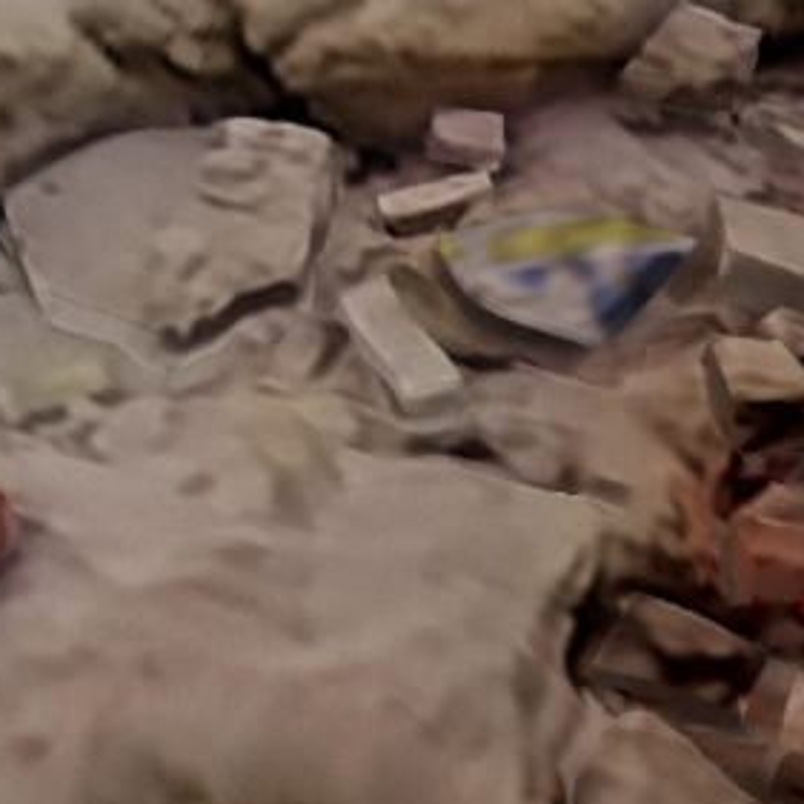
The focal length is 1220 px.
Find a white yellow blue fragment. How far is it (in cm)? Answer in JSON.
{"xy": [507, 264], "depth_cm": 26.7}
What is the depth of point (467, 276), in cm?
26.5
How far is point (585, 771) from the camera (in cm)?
15.9
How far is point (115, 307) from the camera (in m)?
0.272
